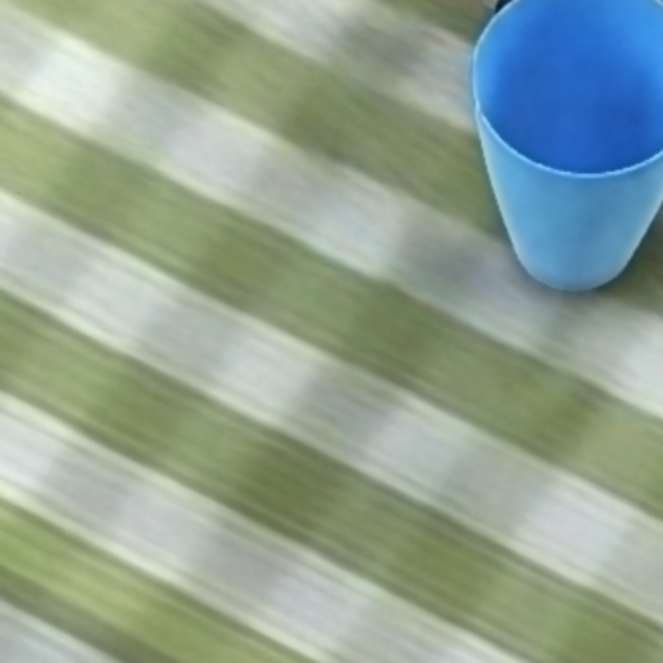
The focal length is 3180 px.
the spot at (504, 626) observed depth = 106.8 cm.
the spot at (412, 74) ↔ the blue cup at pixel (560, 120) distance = 7.8 cm.
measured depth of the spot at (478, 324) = 112.0 cm.
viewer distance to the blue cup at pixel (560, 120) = 111.1 cm.
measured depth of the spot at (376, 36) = 117.5 cm.
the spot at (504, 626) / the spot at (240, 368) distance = 13.3 cm.
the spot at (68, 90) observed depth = 116.8 cm.
